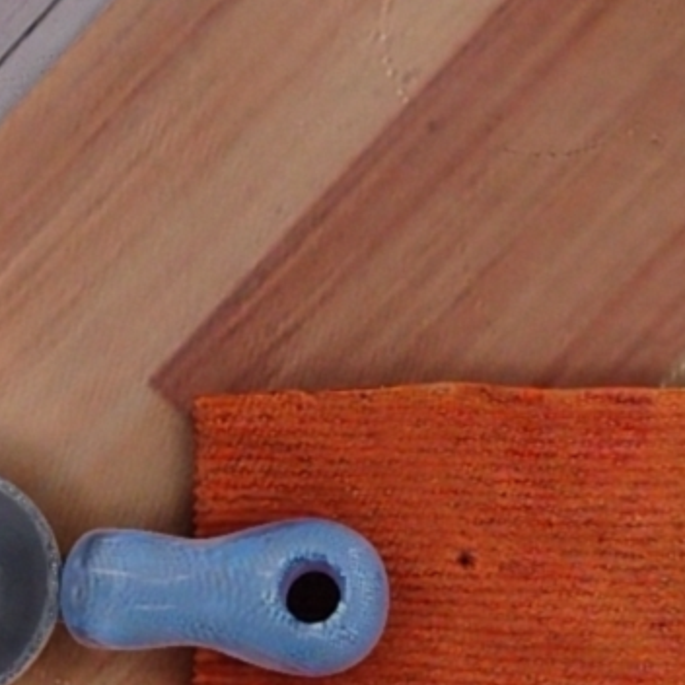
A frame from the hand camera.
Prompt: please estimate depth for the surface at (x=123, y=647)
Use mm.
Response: 189 mm.

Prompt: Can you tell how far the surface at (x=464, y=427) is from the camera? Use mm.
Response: 199 mm.

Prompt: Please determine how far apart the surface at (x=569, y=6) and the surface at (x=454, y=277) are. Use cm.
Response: 5 cm.

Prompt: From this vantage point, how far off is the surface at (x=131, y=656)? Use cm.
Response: 20 cm.

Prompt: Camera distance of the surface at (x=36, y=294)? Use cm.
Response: 21 cm.

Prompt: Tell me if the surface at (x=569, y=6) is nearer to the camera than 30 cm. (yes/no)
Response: Yes.

